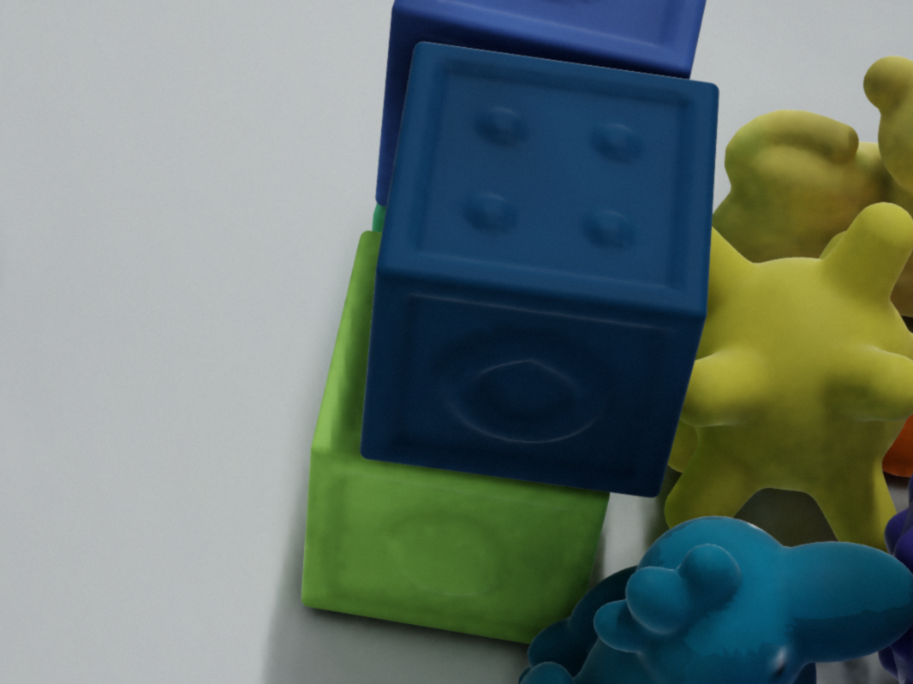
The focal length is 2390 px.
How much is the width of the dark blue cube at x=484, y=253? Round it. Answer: approximately 5 centimetres
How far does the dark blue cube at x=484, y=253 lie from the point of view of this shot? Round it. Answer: approximately 39 centimetres
